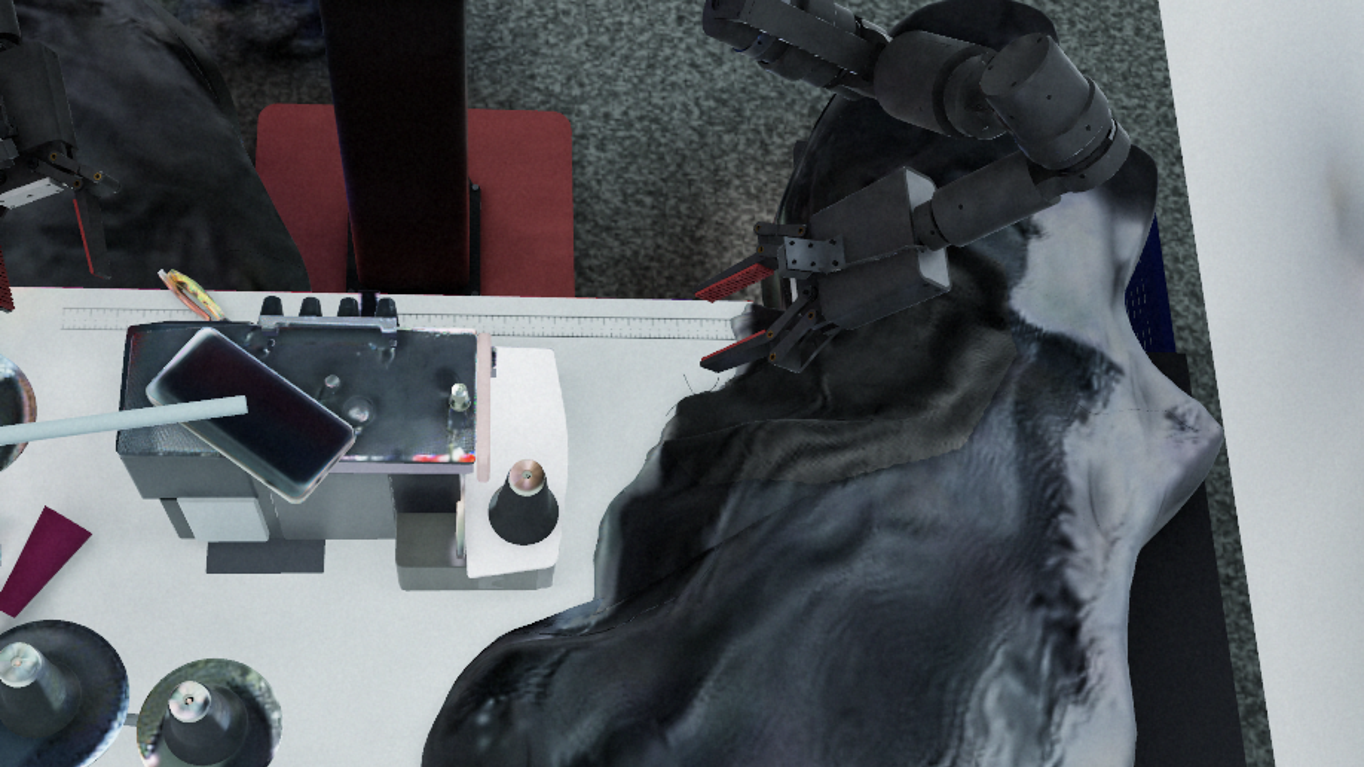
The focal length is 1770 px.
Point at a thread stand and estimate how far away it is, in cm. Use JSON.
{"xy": [82, 647], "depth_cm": 145.9}
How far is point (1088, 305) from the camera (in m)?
1.72
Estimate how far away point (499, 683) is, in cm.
152.6
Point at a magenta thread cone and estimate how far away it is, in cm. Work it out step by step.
Position in the image: (49, 535)
Edges: (13, 617), (69, 518)
Span in the image = sqrt((69 - 13)**2 + (617 - 518)**2) = 114 px
True span ~ 10.3 cm
Depth = focal length * true span / span in the image = 1770 * 10.3 / 114 = 159.9 cm
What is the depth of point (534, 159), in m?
2.71
